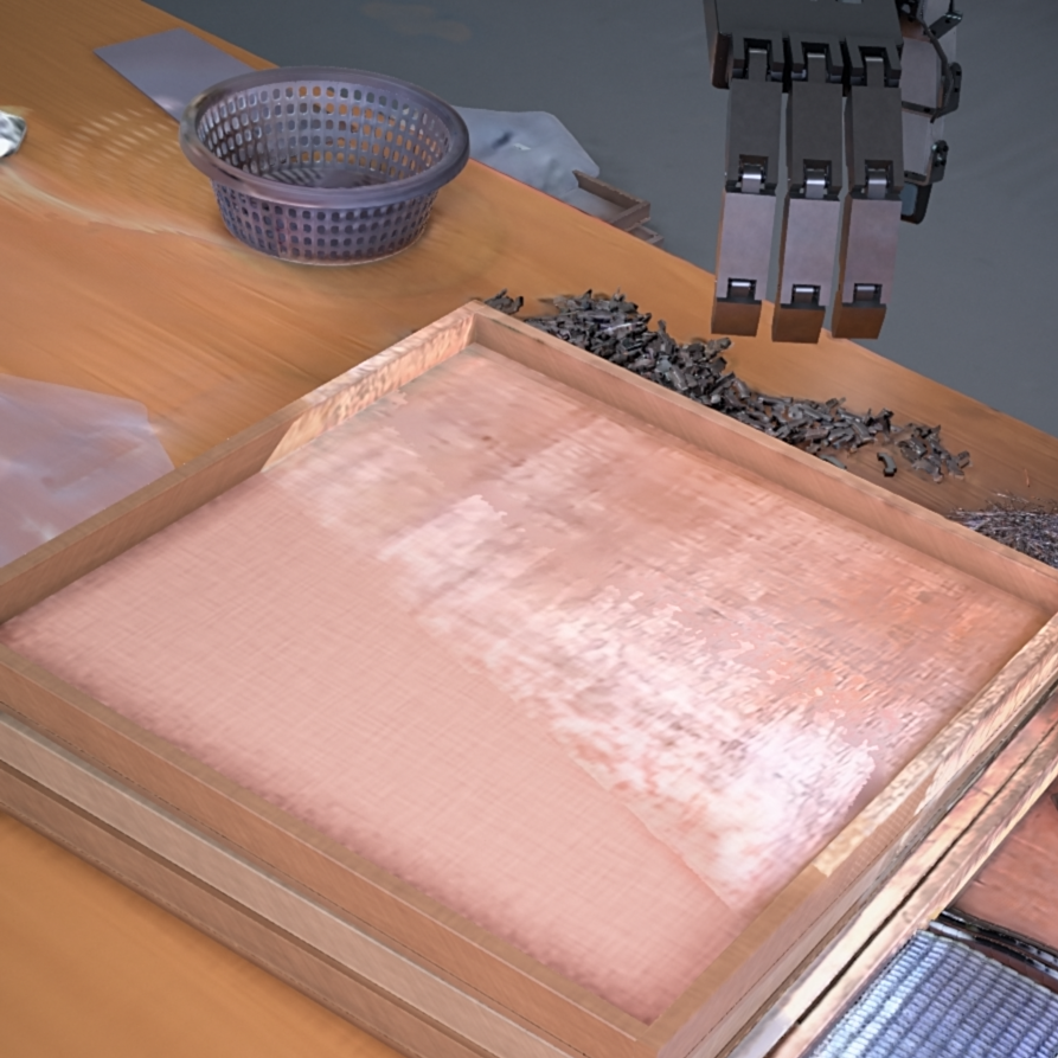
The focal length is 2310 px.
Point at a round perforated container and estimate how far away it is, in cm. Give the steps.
Position in the image: (306, 232)
Endpoints: (194, 165), (465, 165)
Size in pixels = 465 - 194 = 271 px
True size ≈ 16.8 cm
Distance from the camera = focal length × true size / size in pixels = 2310 × 16.8 / 271 = 143.2 cm
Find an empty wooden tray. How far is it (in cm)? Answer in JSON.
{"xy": [565, 693], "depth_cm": 106.9}
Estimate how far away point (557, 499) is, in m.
1.191
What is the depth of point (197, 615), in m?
1.081
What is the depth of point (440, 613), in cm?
110.5
